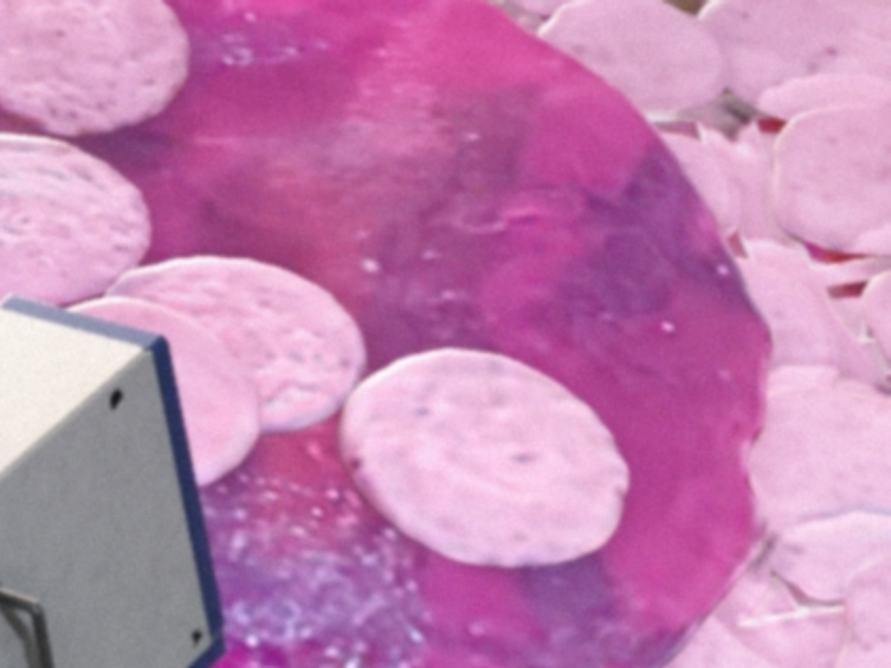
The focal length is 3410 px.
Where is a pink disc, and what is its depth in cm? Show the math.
Location: (494, 464)
Edge pixels: (350, 394), (616, 527)
Span in the image = √((616 − 350)² + (527 − 394)²) = 297 px
Physical span ≈ 8.6 cm
Distance from the camera = focal length × physical span / span in the image = 3410 × 8.6 / 297 = 98.7 cm
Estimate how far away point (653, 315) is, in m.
1.046
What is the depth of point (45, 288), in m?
1.007
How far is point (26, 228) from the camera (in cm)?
102.0
